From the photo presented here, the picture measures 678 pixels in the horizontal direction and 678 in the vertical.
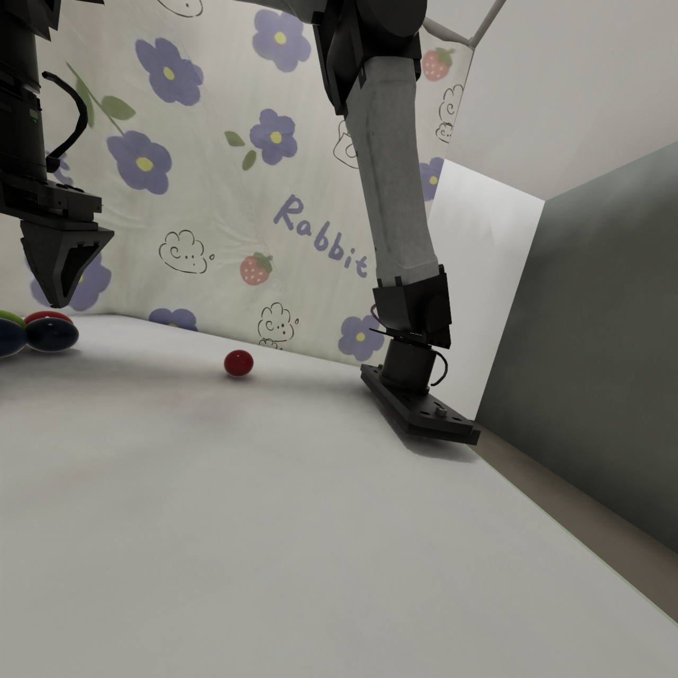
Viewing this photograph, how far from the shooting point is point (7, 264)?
11.41 inches

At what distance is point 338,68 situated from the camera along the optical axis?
21.6 centimetres

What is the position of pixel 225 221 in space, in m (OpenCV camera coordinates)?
(-0.255, -0.266, 0.494)

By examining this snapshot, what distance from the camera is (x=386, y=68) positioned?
0.625 ft

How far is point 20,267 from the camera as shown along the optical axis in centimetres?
30.2

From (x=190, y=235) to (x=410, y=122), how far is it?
48.0 centimetres

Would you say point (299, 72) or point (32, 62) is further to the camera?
point (299, 72)

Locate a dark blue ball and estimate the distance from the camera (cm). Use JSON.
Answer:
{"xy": [51, 332], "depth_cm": 21.4}

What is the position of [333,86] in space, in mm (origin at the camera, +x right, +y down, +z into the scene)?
(-5, -265, 229)

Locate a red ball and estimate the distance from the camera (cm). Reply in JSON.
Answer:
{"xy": [239, 361], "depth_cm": 27.1}

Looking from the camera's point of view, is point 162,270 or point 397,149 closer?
point 397,149

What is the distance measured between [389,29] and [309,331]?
0.461m

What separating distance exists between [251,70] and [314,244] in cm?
37.7

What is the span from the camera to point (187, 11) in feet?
1.504

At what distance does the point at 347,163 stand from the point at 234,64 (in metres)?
0.299

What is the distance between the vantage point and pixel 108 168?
401mm

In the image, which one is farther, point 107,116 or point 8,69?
point 107,116

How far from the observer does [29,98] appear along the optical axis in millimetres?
149

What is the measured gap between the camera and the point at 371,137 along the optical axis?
213 millimetres
